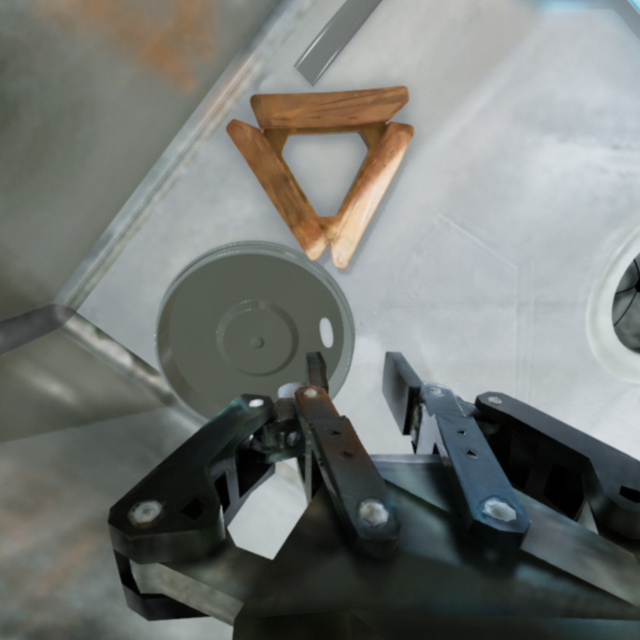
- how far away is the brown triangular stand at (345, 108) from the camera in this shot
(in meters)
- Close to 0.17 m.
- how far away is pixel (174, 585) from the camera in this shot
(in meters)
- Close to 0.07 m.
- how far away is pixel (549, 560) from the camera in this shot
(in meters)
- Close to 0.07 m.
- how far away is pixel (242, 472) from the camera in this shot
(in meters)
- Close to 0.12 m.
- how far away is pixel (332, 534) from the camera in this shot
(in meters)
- Close to 0.07 m.
